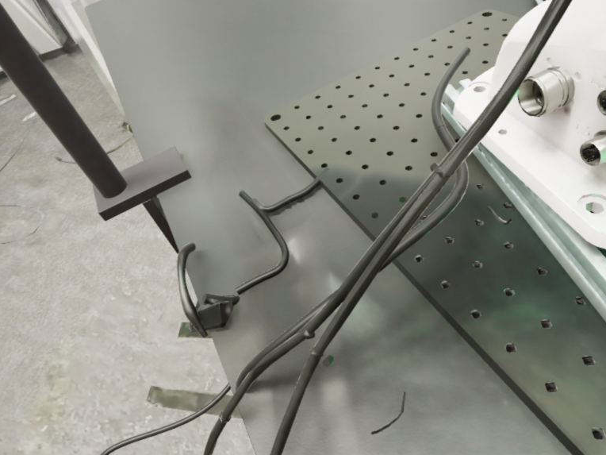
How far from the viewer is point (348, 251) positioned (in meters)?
0.31

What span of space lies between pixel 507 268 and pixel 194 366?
3.377ft

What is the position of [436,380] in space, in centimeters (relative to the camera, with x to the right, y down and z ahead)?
(7.5, 8.6, 23.5)

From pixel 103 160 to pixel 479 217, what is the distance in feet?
1.04

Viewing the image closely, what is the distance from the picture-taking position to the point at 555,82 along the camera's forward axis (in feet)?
0.73

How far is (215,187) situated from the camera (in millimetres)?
391

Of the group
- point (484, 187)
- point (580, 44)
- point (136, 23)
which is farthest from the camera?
point (136, 23)

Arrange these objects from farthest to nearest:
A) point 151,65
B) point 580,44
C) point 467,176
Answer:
point 151,65
point 467,176
point 580,44

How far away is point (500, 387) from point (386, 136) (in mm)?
225

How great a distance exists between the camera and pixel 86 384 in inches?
46.07

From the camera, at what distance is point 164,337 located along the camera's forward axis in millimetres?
1217

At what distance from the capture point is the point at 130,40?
696 millimetres

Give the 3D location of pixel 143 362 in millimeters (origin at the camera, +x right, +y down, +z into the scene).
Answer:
(-448, 378, 1177)

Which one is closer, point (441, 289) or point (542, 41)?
point (542, 41)

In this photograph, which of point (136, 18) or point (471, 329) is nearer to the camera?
point (471, 329)

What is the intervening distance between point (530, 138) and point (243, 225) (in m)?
0.22

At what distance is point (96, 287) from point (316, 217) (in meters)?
1.30

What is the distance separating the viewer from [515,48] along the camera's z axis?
0.26 m

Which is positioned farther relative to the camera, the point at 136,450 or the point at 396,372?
the point at 136,450

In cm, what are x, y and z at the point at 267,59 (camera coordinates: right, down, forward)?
(-4.5, -21.5, 54.1)

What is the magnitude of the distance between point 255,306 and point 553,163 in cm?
20.9

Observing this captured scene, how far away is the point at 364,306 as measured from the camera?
0.904 ft

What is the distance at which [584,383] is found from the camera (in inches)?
8.22
